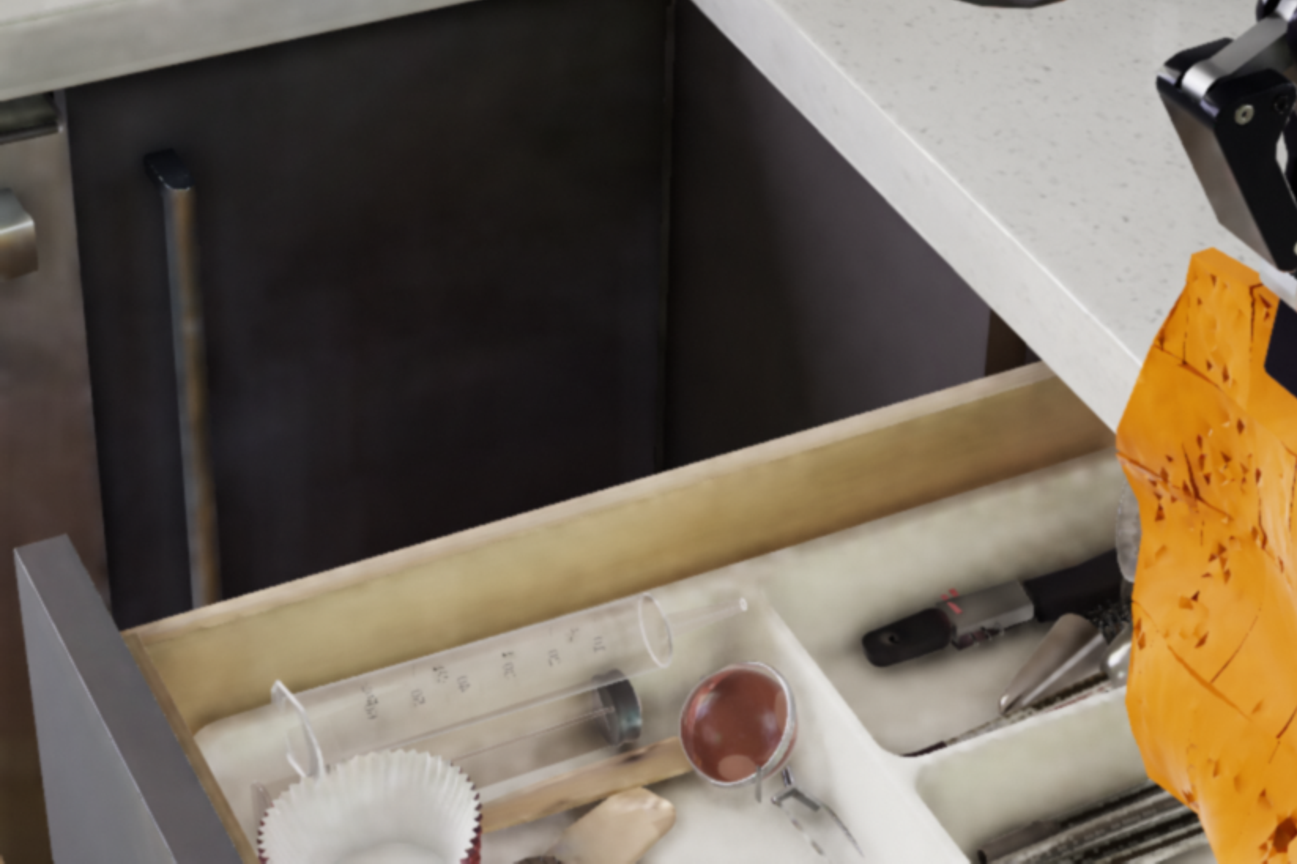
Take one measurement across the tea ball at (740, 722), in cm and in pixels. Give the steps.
True size: about 4.8 cm
Endpoints: (710, 783), (769, 665)
Apparent size = sqrt((769 - 710)^2 + (783 - 665)^2) = 132 px
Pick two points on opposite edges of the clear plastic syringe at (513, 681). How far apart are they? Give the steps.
True size: about 14.2 cm
Endpoints: (283, 737), (672, 644)
Apparent size = sqrt((672 - 283)^2 + (737 - 644)^2) = 400 px
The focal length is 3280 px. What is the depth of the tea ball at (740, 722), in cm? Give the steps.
Depth = focal length * true size / apparent size = 3280 * 4.8 / 132 = 119.3 cm
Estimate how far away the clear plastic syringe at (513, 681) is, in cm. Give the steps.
Depth = focal length * true size / apparent size = 3280 * 14.2 / 400 = 116.4 cm
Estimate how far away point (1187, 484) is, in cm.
93.9
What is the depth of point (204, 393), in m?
1.445
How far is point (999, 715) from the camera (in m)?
1.236
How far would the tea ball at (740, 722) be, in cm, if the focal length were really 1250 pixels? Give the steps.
Depth = focal length * true size / apparent size = 1250 * 4.8 / 132 = 45.5 cm
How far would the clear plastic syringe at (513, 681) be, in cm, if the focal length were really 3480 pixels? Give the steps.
Depth = focal length * true size / apparent size = 3480 * 14.2 / 400 = 123.5 cm
